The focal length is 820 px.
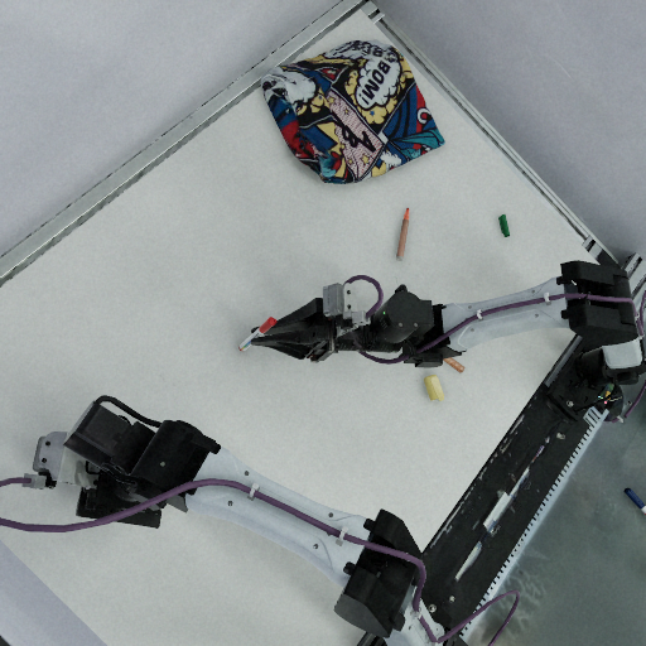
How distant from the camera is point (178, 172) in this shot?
1.282m

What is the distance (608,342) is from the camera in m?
1.130

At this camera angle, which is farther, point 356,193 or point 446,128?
point 446,128

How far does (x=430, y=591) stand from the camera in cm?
123.7

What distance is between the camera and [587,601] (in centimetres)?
133.8

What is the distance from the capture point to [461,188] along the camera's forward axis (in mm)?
1502

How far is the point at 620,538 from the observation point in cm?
140.3

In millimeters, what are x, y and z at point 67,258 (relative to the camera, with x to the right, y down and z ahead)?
(-364, -93, 1171)

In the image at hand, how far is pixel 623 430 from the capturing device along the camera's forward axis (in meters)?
1.477

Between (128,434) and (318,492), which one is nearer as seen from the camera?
(128,434)

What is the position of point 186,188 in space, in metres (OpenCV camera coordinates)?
(-0.213, -0.209, 1.279)

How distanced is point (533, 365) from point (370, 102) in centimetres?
53.9

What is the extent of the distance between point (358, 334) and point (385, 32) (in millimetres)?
711

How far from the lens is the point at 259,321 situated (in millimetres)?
1261

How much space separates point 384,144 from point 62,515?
0.804 meters

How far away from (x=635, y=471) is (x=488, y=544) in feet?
1.131

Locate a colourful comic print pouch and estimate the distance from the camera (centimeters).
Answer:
(358,104), 141.2 centimeters

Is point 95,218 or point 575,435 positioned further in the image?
point 575,435
